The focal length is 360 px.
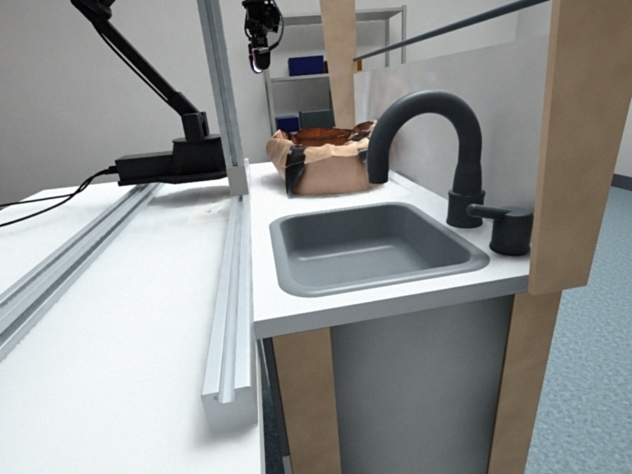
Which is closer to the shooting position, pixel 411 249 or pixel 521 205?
pixel 521 205

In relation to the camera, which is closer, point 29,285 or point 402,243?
point 29,285

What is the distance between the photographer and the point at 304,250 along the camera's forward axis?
1.745ft

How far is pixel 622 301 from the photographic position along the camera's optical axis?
1.482 m

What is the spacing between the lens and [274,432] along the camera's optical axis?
1041 millimetres

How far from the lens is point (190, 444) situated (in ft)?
0.685

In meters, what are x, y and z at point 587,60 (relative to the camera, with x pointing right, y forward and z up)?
(0.192, 0.253, 0.125)

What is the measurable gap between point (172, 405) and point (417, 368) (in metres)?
0.223

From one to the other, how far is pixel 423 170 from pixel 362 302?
373 millimetres

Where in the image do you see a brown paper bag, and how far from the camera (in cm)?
(322, 176), 60.8 cm

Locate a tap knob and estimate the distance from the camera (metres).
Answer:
[511,228], 0.348 metres

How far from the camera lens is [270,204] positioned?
0.597 meters

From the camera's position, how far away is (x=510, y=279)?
32.2 cm

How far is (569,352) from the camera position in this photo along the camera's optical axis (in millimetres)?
1240

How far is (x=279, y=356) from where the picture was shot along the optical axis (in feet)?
1.009

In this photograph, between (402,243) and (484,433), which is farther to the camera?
(402,243)

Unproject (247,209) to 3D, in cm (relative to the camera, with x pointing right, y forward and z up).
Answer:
(-10.0, 52.7, 4.0)

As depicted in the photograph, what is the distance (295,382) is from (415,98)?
30.6 centimetres

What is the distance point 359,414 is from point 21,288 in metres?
0.360
